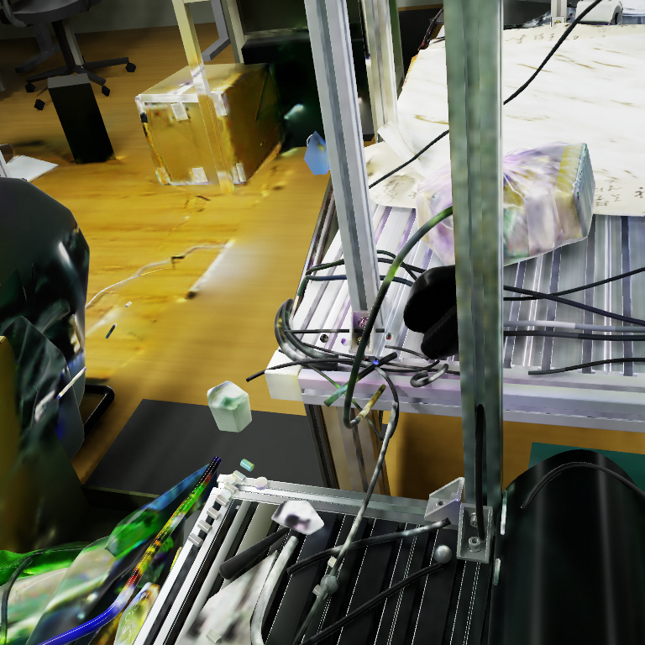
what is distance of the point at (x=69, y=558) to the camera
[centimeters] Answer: 106.5
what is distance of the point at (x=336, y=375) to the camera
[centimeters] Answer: 83.2
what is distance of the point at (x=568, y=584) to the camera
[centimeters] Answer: 56.7
